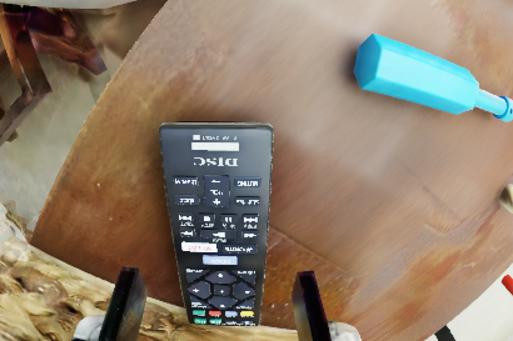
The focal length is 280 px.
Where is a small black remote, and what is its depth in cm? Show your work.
Pixel: (222, 260)
Edge pixels: (170, 223), (268, 223)
Apparent span = 268 - 170 = 98 px
Real span ~ 4.4 cm
Distance = focal length * real span / apparent span = 280 * 4.4 / 98 = 12.6 cm
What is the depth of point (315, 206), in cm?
13.8
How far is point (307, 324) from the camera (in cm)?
8.4
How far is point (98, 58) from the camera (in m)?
0.639
